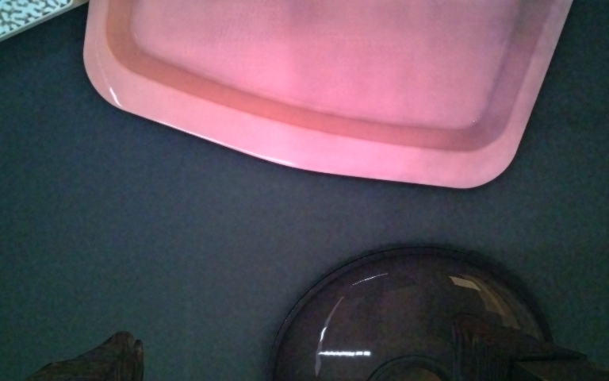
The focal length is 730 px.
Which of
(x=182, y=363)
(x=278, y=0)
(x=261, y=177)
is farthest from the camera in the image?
(x=182, y=363)

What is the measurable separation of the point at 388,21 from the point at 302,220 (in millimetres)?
78

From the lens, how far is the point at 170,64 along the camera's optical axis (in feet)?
0.81

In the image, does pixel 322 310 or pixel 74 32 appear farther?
pixel 322 310

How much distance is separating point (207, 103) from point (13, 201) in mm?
83

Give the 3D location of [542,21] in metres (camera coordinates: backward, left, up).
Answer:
(-0.238, -0.078, 0.056)

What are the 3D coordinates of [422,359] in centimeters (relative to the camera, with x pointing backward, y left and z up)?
(-27.1, -4.4, -6.3)

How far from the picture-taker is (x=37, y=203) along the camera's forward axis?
0.26 meters

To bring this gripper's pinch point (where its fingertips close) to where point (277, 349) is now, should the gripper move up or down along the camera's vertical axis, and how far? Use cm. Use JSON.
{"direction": "down", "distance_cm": 3.0}

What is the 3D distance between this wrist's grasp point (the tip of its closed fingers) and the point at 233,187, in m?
0.12

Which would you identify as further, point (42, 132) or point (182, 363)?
point (182, 363)

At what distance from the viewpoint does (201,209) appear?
0.27m

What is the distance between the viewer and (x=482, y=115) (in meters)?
0.26

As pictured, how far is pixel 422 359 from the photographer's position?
0.27 m

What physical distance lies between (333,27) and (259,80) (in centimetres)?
3.1

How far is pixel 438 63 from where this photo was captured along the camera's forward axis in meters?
0.25

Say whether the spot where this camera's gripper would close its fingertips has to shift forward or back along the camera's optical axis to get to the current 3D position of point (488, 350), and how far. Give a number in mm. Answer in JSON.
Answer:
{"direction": "back", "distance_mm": 20}

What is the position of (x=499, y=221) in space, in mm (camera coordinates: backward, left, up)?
(-270, -73, -11)

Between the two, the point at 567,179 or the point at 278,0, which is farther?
the point at 567,179

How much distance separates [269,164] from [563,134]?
106 millimetres

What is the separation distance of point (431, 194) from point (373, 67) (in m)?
0.05

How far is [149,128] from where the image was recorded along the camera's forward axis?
25.6cm

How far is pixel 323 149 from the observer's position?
24.9cm

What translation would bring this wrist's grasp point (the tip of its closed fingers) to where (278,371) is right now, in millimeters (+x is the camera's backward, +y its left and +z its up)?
(-128, 8, -39)

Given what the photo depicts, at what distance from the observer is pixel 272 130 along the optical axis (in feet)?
0.81

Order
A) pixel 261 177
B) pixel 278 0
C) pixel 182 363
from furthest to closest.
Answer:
pixel 182 363, pixel 261 177, pixel 278 0

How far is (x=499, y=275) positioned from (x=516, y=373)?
0.15 metres
